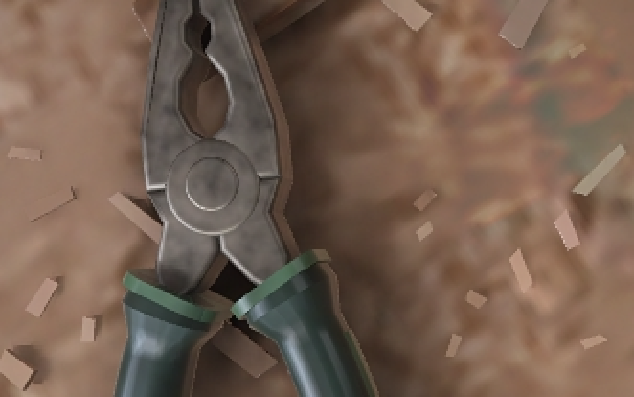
### Can you tell how far point (190,204) is from the camera?
16.7 centimeters

### Along the viewing direction, how far away is point (156,363)?
16.6 centimeters

### From where this photo was taken, how far away is the green handled pliers at (219,177)?
16.6 centimeters

### is the camera less than 20 centimeters away from point (154,376)
Yes or no?
yes

